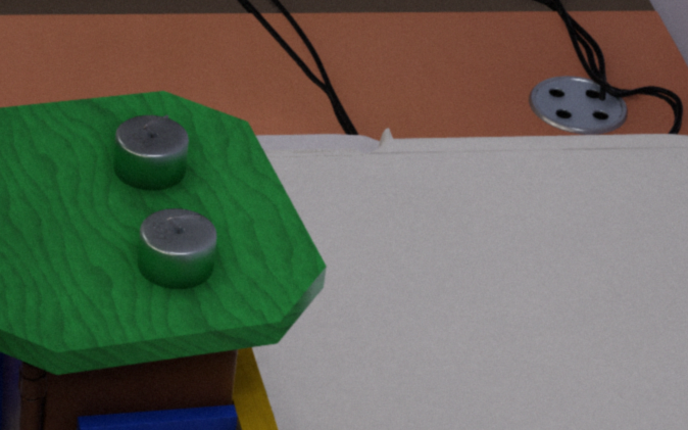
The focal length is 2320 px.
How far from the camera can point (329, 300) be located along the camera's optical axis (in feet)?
3.202

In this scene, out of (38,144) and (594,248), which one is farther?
(594,248)

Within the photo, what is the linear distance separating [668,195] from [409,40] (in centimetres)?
52.7

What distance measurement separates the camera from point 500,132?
149.4 cm

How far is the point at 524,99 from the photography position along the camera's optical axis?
5.014ft

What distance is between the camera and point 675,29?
5.285 feet

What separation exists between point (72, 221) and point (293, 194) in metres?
0.279

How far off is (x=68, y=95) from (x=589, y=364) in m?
0.596

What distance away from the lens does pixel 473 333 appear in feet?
3.181

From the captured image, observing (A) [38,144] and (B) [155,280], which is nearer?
(B) [155,280]

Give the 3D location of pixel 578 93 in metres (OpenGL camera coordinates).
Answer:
(0.155, 0.080, -1.538)

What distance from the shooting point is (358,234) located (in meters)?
1.016

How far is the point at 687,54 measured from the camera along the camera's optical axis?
1.590m

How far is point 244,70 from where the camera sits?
4.980 feet

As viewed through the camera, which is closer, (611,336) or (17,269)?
(17,269)

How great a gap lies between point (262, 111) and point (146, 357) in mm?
767

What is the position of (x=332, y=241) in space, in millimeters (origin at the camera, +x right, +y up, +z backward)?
(-5, -12, -1009)
